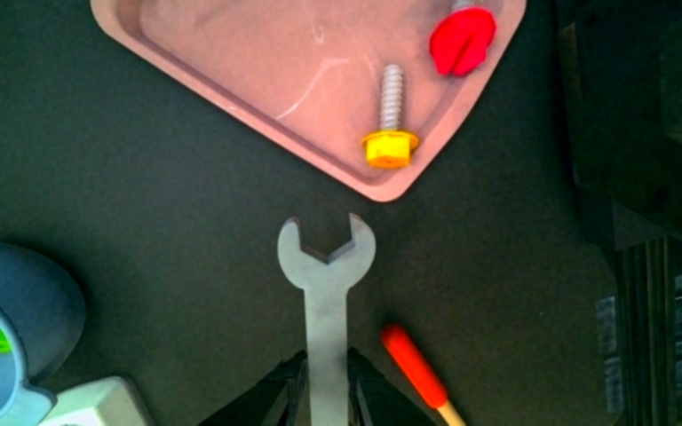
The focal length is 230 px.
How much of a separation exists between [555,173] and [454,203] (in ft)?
0.24

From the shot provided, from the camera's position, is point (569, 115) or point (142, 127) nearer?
point (569, 115)

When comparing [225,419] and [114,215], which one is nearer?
[225,419]

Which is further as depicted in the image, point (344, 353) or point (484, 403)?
point (484, 403)

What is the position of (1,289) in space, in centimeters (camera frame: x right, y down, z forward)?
(-19.3, 4.4, 12.8)

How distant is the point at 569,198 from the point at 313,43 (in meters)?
0.21

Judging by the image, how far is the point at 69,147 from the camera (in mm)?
156

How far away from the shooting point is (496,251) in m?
0.18

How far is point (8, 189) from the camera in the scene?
16.2 cm

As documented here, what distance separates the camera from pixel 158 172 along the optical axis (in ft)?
0.53

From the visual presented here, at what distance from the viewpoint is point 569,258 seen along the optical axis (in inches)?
6.99

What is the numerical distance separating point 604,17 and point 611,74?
0.090ft

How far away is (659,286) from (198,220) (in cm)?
34.6

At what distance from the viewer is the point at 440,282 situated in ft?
0.59

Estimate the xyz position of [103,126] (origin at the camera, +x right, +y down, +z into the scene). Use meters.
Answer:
(-0.162, -0.059, 0.154)

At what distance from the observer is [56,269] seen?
6.30 inches

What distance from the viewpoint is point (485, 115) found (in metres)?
0.15
